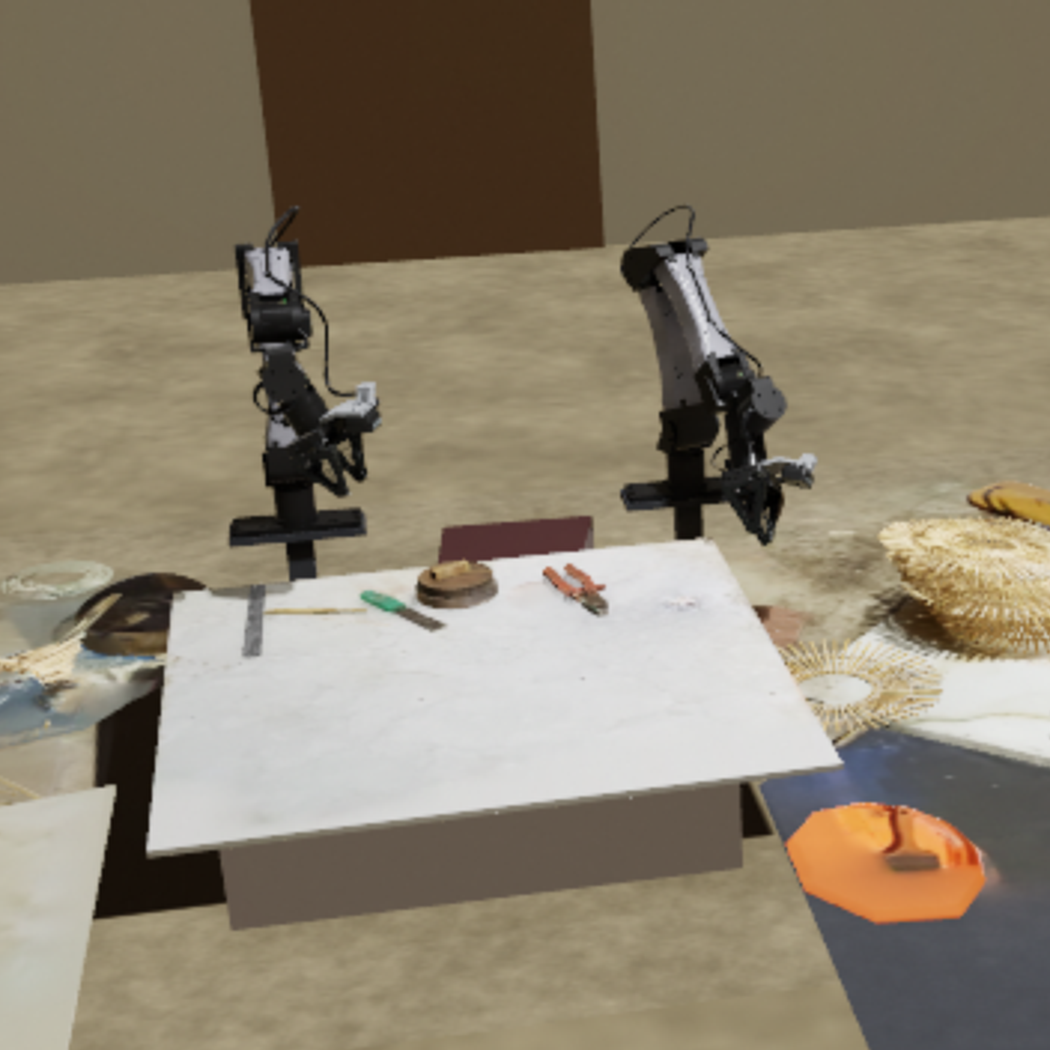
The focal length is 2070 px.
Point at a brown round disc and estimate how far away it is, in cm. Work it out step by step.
Location: (484, 589)
Edge pixels: (414, 584), (497, 584)
Apparent size = 497 - 414 = 83 px
Physical size: about 11.7 cm
Depth = focal length * physical size / apparent size = 2070 * 11.7 / 83 = 291.8 cm
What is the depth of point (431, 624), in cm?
287.6
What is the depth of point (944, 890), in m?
2.478
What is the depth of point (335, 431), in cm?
286.6
